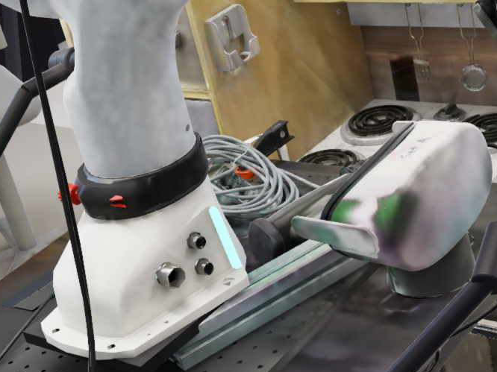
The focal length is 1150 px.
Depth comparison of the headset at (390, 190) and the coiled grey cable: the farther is the coiled grey cable.
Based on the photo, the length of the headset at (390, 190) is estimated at 0.18 m.
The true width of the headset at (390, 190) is 0.12 m.
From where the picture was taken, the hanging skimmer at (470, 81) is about 1.82 m away.
